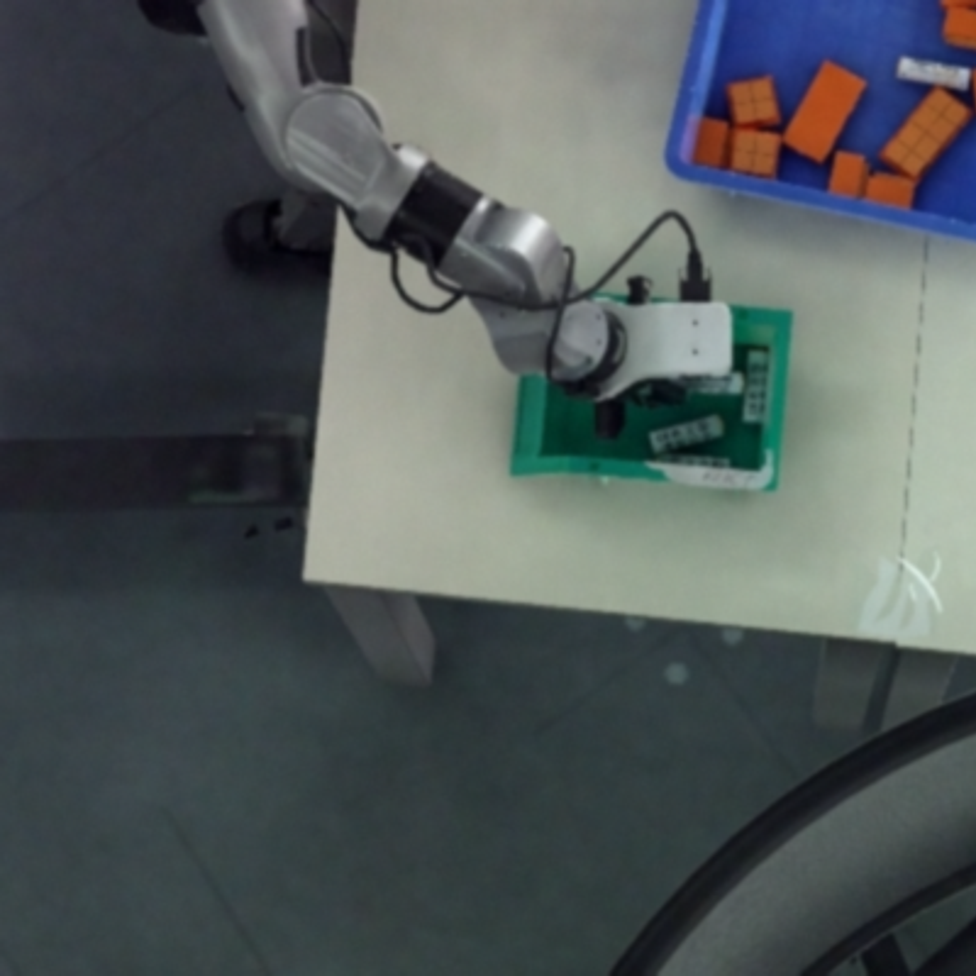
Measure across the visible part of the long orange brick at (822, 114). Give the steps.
Physical size ≈ 6.5 cm
Edges: (801, 153), (846, 70)
Apparent size = √((846 − 801)² + (153 − 70)²) = 94 px
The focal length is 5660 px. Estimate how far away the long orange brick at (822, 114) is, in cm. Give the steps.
Distance from the camera = focal length × physical size ÷ apparent size = 5660 × 6.5 ÷ 94 = 391.4 cm
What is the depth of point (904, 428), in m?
3.86
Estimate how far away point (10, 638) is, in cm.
460.5
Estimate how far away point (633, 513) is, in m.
3.85
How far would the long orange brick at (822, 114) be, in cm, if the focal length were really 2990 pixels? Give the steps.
Distance from the camera = focal length × physical size ÷ apparent size = 2990 × 6.5 ÷ 94 = 206.8 cm
